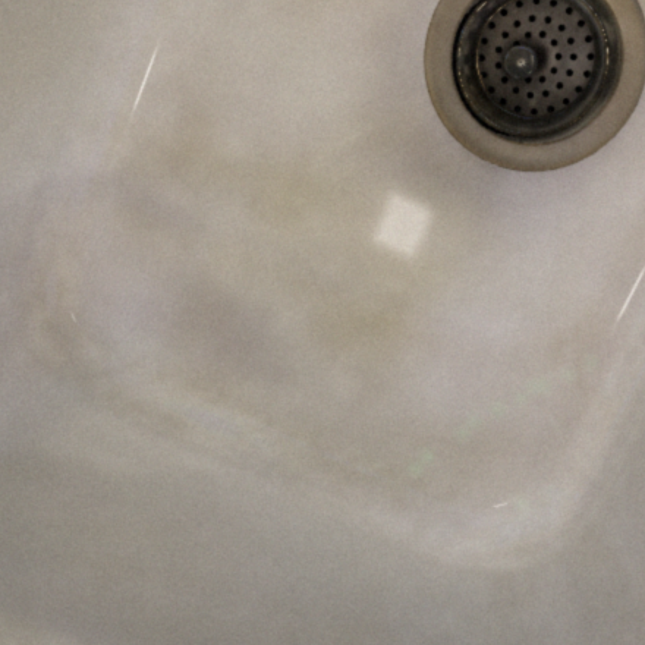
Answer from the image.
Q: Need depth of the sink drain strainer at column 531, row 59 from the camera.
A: roughly 50.4 cm
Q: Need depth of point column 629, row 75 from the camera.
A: roughly 47.6 cm
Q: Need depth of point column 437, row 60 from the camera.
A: roughly 47.8 cm
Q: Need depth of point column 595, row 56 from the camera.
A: roughly 50.6 cm
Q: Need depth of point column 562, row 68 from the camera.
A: roughly 51.4 cm
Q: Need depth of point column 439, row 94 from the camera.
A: roughly 48.1 cm
